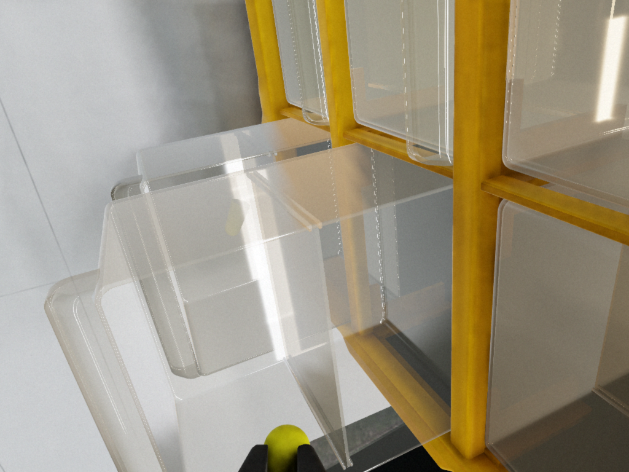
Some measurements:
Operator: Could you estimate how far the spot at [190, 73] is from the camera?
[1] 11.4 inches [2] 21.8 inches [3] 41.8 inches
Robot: [1]
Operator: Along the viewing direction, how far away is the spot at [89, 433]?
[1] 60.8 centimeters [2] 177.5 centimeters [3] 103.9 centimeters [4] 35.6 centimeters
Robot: [4]
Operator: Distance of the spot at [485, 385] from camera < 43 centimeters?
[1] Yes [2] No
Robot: [1]
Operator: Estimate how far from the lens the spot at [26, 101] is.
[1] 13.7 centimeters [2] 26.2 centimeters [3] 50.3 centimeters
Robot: [2]
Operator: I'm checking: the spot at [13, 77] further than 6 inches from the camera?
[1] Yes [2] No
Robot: [1]
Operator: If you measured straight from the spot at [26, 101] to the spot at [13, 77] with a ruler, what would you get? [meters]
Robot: 0.014 meters.
